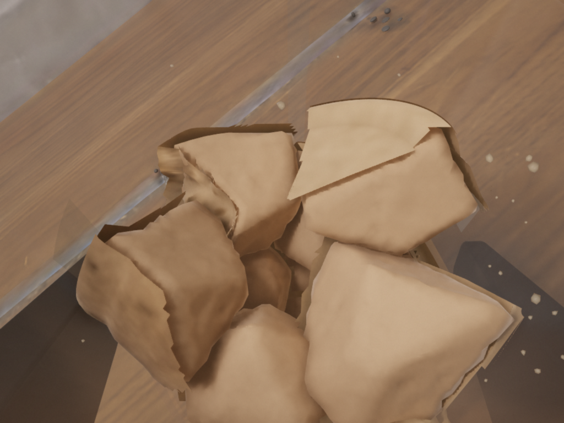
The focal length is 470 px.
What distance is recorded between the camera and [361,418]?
7.4 cm

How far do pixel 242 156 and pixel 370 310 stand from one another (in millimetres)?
43

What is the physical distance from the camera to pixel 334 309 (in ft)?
0.259

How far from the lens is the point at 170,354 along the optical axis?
2.76 inches

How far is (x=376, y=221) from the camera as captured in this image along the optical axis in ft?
0.278

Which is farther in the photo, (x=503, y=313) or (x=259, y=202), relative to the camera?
(x=259, y=202)

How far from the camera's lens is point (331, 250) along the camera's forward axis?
0.087 meters

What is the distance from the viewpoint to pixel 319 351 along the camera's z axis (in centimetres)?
7.7

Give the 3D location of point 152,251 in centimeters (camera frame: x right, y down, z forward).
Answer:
(-2.0, 0.6, 7.4)

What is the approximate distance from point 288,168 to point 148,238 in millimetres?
37

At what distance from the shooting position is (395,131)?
3.27 inches

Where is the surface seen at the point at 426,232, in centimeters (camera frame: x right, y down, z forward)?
(2.6, 0.4, 8.7)

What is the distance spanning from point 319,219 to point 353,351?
0.078 ft

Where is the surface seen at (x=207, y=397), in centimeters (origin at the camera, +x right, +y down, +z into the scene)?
(-1.2, 3.0, 7.7)

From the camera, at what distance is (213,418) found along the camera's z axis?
7.6 centimetres

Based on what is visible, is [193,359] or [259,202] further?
[259,202]

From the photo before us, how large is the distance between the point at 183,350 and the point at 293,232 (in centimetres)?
4.3

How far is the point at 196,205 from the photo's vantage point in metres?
0.094

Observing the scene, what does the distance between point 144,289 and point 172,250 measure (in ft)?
0.034

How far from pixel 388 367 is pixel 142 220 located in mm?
45
